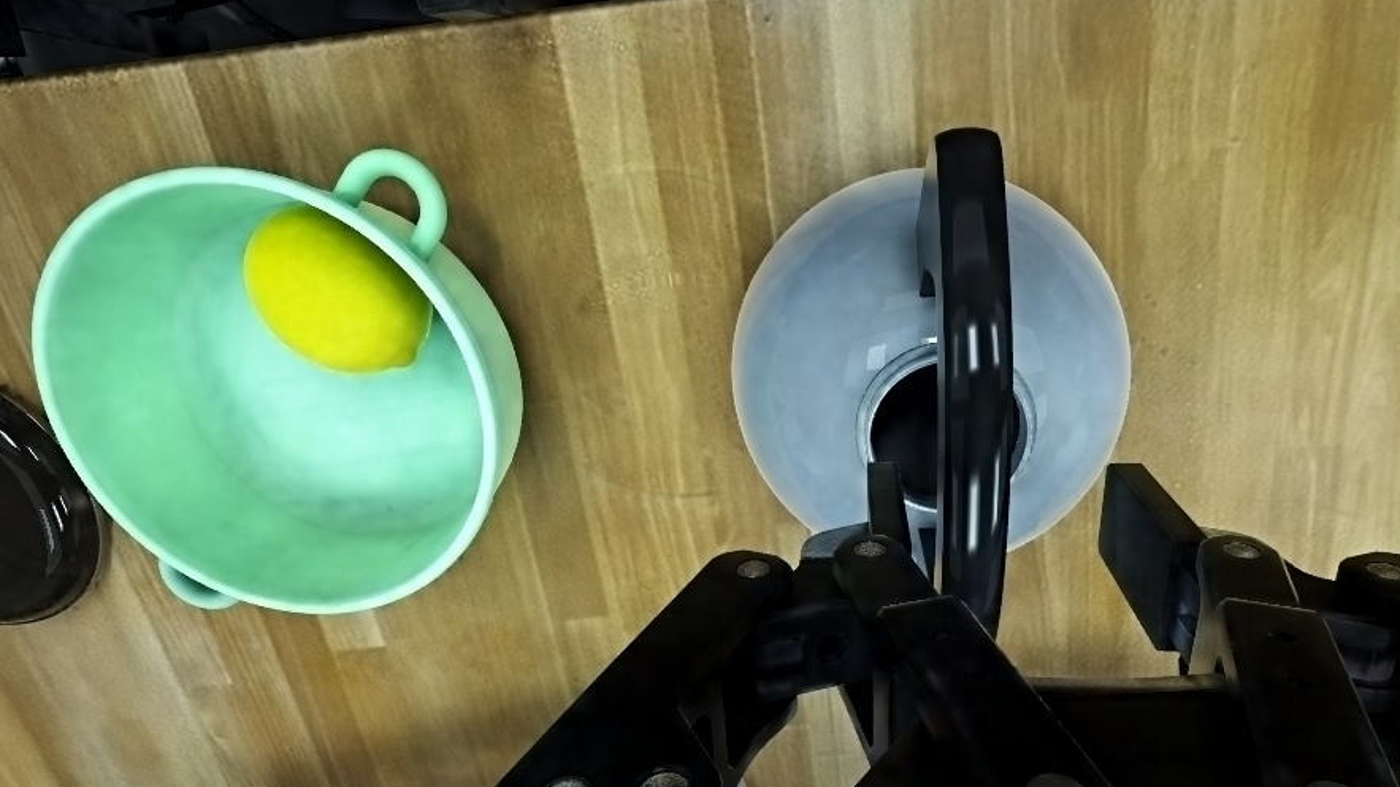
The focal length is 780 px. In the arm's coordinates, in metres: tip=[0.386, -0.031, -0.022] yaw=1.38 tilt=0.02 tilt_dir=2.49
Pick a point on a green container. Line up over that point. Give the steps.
Green container: at (413, 457)
Where the gripper would land: (990, 487)
Gap right in the picture ≈ -0.212 m
Gap up in the picture ≈ -0.038 m (measured parallel to the ground, though from here the point appears above the landing spot)
Picture right, in the arm's axes = (cos(yaw), sin(yaw)) = (cos(1.38), sin(1.38)) = (0.190, 0.982)
Picture up, in the arm's axes = (-sin(yaw), cos(yaw)) = (-0.982, 0.190)
Move = gap right × picture right + gap up × picture up = -0.212 × (0.190, 0.982) + (-0.038) × (-0.982, 0.190) = (-0.003, -0.215) m
Target = tip + move = (0.386, -0.031) + (-0.003, -0.215) = (0.383, -0.246) m
Length of the move = √((-0.003)² + (-0.215)²) = 0.215 m
Lined up already (within 0.02 m)? 0.215 ≥ 0.02, so no
